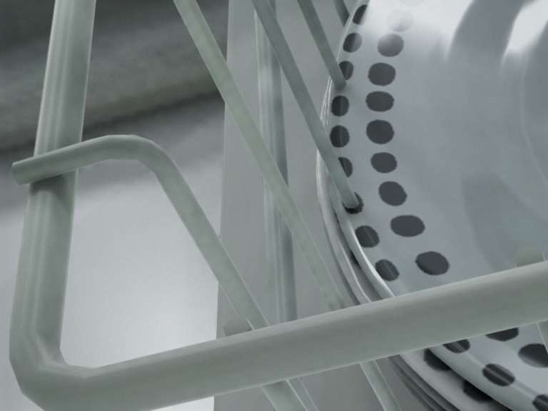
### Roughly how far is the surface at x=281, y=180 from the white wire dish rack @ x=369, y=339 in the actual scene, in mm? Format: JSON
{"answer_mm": 101}

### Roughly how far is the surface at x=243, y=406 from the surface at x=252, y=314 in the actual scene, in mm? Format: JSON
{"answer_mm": 188}

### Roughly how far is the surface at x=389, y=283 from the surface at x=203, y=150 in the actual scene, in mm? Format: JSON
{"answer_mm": 408}

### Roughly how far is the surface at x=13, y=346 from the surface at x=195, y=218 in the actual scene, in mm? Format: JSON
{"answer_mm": 34}

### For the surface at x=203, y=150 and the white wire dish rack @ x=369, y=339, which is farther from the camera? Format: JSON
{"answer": "surface at x=203, y=150"}

